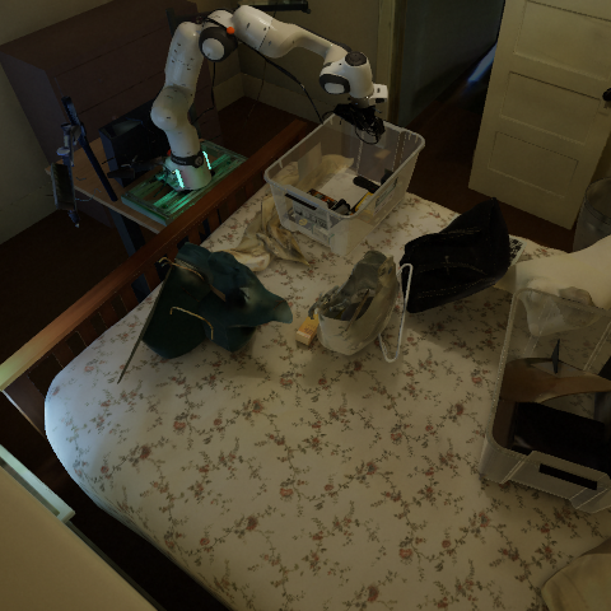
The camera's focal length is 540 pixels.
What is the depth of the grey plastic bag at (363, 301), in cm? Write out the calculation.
Real size ≈ 32.8 cm
Endpoints: (319, 341), (395, 273)
Size in pixels = sqrt((395 - 319)^2 + (341 - 273)^2) = 102 px
Depth = focal length * real size / size in pixels = 540 * 32.8 / 102 = 173.6 cm
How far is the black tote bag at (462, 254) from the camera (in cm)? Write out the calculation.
Real size ≈ 36.0 cm
Endpoints: (411, 278), (508, 234)
Size in pixels = sqrt((508 - 411)^2 + (278 - 234)^2) = 107 px
Depth = focal length * real size / size in pixels = 540 * 36.0 / 107 = 181.7 cm
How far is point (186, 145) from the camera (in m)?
2.042
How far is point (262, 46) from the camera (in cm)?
173.5
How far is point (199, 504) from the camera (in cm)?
144.7
